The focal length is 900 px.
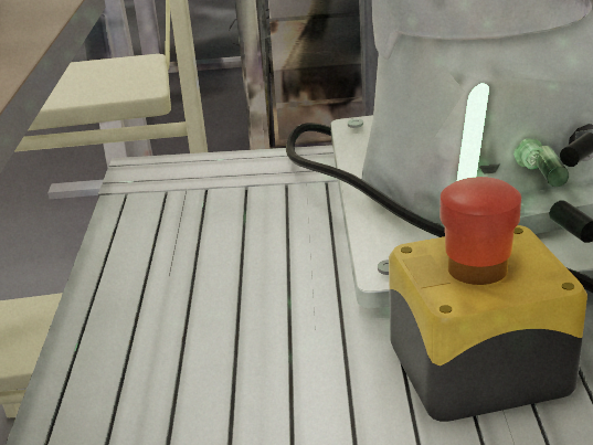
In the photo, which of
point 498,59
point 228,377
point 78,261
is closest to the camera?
point 228,377

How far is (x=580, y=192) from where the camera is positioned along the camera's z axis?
1.770ft

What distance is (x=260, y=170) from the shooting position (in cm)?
69.4

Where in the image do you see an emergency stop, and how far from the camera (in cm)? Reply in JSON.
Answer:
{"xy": [504, 316], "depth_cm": 40.7}

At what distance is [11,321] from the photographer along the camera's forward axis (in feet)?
4.276

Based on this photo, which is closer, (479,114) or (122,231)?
(479,114)

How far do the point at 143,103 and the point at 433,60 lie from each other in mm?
691

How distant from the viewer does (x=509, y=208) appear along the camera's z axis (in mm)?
406

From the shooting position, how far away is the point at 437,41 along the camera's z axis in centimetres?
51.3

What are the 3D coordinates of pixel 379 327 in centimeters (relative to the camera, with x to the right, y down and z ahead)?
(4.7, 5.9, 50.4)

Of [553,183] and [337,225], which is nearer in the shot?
[553,183]

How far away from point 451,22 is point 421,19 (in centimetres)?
1.7

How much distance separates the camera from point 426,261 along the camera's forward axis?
44.7 cm

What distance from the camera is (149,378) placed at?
0.476m

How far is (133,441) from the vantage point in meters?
0.433

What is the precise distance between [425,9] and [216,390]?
0.780ft

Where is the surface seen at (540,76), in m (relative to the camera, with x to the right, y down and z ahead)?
(0.138, -0.082, 0.510)

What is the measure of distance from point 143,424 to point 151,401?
1.8cm
